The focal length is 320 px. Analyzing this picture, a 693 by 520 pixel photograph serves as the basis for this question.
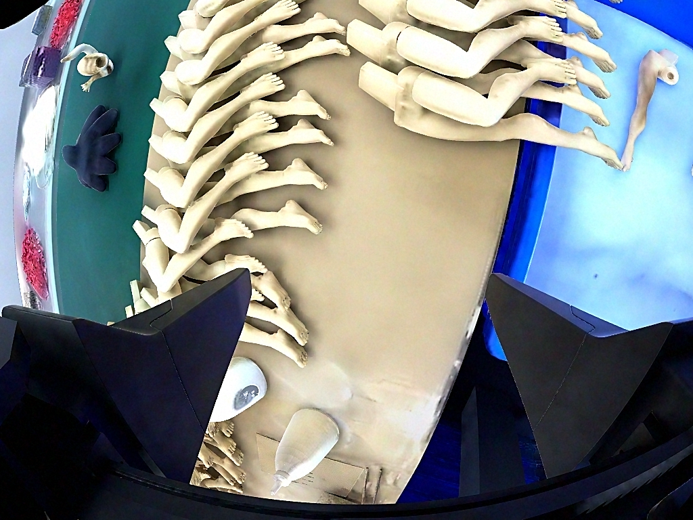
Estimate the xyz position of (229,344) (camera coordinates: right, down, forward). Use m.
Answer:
(-0.036, 0.026, 0.092)

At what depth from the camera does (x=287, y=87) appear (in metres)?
0.26

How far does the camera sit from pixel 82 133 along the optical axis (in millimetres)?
370

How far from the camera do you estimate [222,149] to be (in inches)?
9.63

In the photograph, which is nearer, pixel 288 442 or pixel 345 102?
pixel 345 102

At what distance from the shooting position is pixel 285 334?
293mm

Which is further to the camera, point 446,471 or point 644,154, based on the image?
point 446,471

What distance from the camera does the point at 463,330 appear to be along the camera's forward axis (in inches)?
9.91

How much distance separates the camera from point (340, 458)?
1.048ft

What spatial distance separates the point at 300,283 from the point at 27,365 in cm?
25.9

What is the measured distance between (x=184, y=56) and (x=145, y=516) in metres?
0.36

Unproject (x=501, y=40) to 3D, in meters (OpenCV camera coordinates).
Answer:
(0.098, -0.138, 0.154)

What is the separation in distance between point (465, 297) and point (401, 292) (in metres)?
0.05

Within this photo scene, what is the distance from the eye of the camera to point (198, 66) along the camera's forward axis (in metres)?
0.21

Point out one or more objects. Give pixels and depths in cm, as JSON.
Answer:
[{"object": "blue tray", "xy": [514, 260], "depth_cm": 23.3}]

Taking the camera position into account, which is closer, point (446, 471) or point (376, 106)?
point (376, 106)

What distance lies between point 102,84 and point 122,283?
1.172ft

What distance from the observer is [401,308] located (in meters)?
0.27
